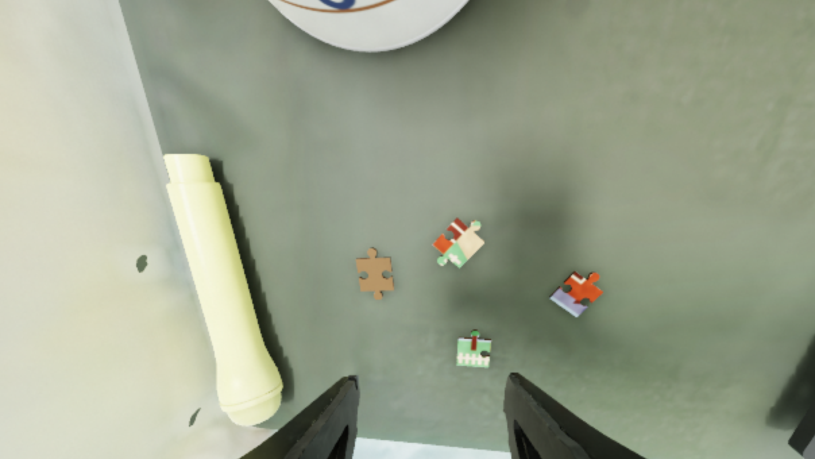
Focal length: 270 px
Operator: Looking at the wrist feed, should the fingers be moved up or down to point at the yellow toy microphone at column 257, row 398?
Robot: down
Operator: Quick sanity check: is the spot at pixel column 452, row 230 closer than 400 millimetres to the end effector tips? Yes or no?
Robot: yes
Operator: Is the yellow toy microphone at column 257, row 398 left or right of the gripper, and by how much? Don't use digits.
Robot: one hundred fifty-five millimetres to the left
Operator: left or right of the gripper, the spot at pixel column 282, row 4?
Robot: left
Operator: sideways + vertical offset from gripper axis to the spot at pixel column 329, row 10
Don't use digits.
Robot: fifty millimetres to the left, one hundred forty-six millimetres up
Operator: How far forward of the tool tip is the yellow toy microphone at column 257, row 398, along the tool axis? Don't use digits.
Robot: one hundred eighteen millimetres
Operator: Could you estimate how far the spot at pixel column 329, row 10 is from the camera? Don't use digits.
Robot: one hundred thirty-six millimetres
